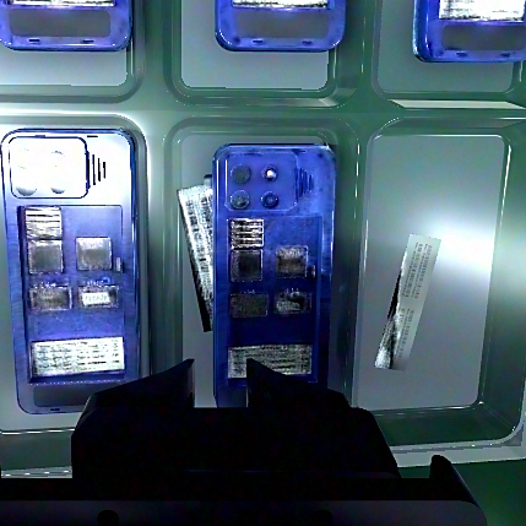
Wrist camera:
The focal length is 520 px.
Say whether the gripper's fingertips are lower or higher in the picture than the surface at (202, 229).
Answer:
The gripper's fingertips are lower in the picture.
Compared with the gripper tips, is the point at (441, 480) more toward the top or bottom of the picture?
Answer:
The point at (441, 480) is nearer the bottom of the picture than the gripper tips.
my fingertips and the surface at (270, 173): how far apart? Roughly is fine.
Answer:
I estimate 9 centimeters.
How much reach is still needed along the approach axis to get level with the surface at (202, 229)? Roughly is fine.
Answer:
About 5 centimeters along the axis.
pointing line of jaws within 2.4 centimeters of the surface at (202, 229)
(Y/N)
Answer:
N
